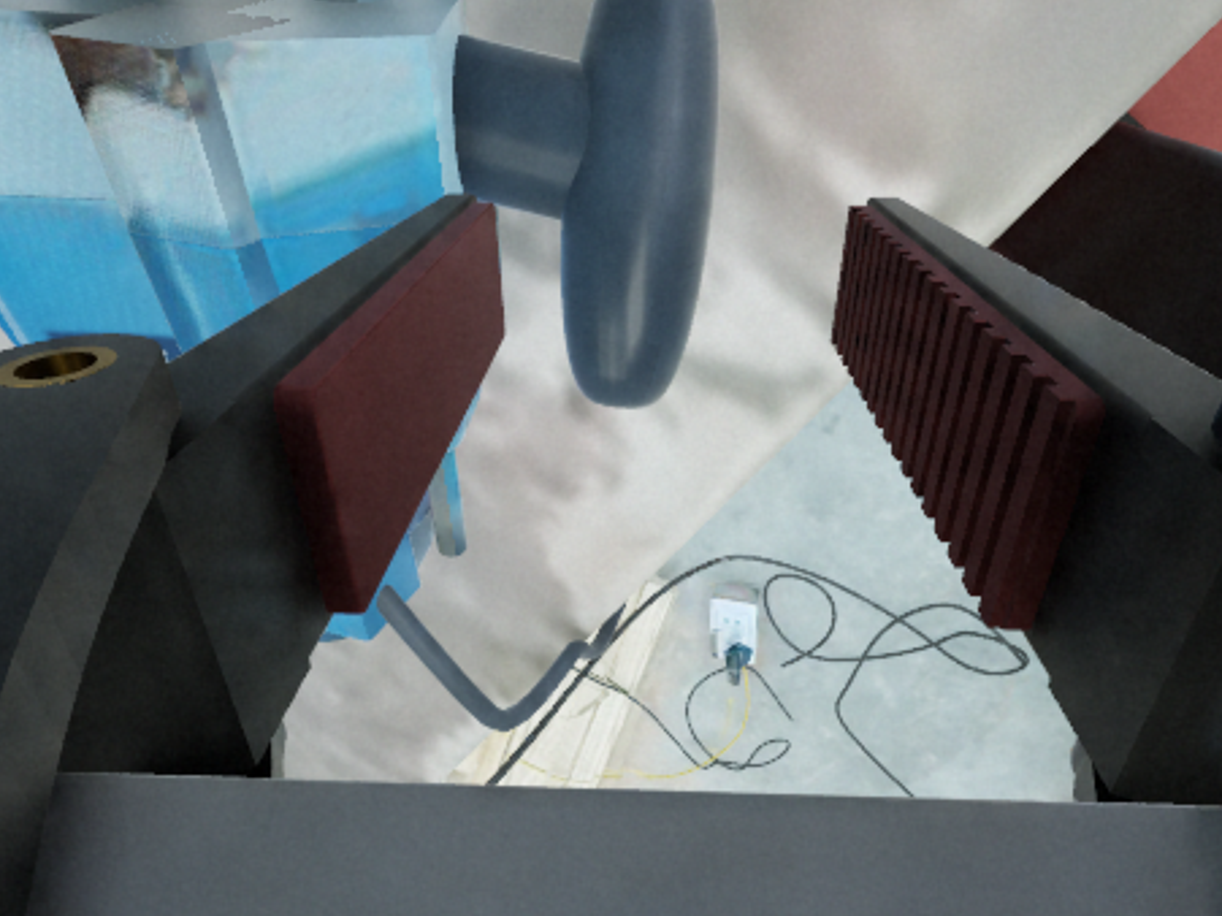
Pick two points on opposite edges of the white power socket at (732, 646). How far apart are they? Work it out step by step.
Actual size ≈ 15.6 cm
Edges: (730, 682), (736, 585)
Size in the image = √((736 - 730)² + (682 - 585)²) = 97 px
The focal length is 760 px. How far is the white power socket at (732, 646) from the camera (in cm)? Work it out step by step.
Distance from the camera = focal length · actual size / size in the image = 760 · 15.6 / 97 = 122.2 cm
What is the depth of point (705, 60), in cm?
15.7
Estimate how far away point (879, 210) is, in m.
0.107
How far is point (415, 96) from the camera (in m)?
0.143
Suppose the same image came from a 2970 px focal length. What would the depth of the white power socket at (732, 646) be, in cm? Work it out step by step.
Distance from the camera = focal length · actual size / size in the image = 2970 · 15.6 / 97 = 477.6 cm
